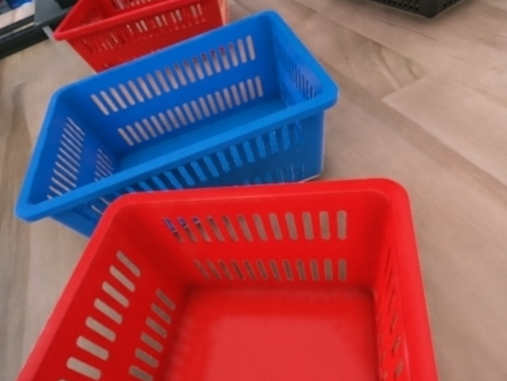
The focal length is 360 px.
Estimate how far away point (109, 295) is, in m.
0.14
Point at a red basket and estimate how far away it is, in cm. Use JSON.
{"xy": [336, 329], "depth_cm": 15.0}
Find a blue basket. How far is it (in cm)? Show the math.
Location: (209, 155)
Edge pixels: (19, 195), (331, 78)
Span in the image = sqrt((331 - 19)^2 + (195 - 78)^2) = 333 px
Real span: about 15.5 cm
Depth = focal length * real span / span in the image = 360 * 15.5 / 333 = 16.8 cm
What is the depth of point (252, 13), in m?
0.40
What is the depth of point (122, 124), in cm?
25.6
